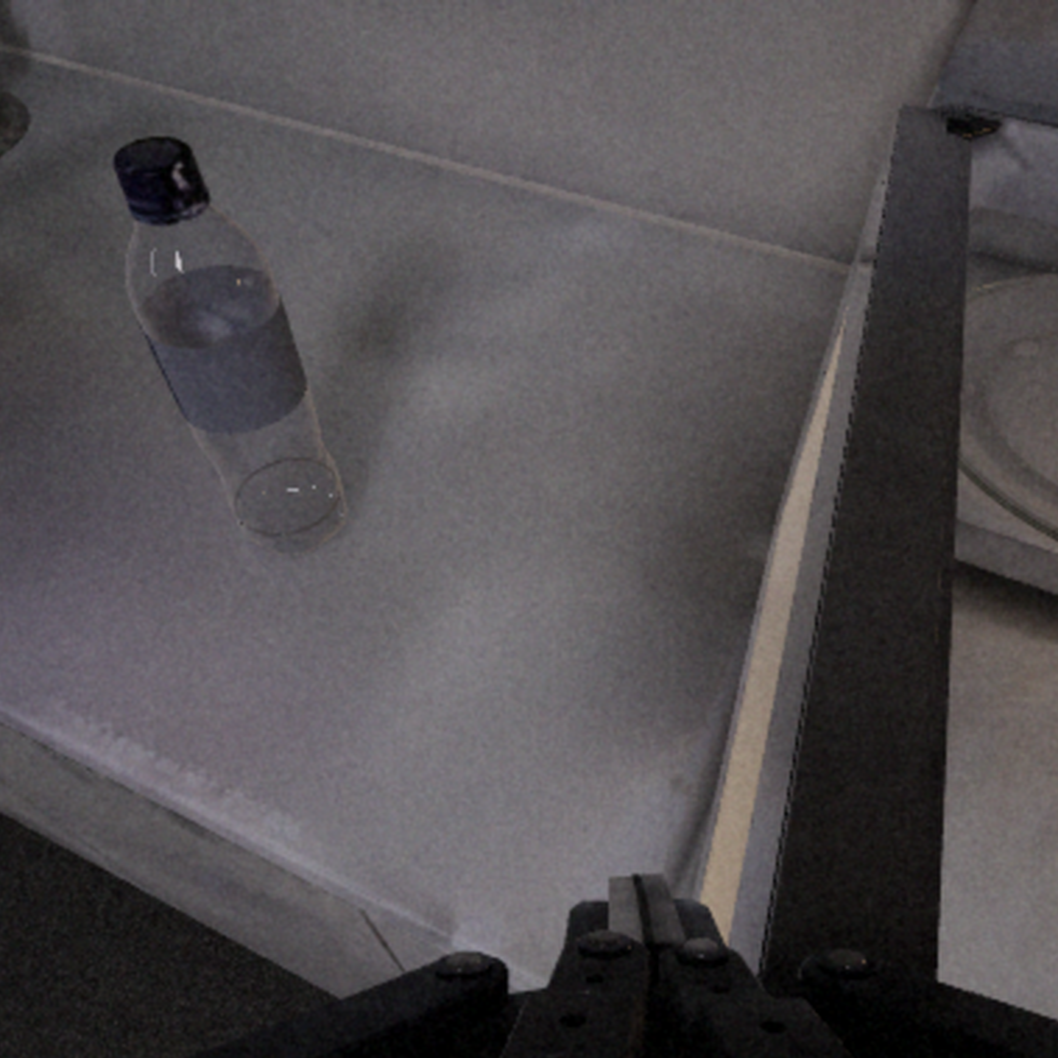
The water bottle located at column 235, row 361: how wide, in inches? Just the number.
2.4
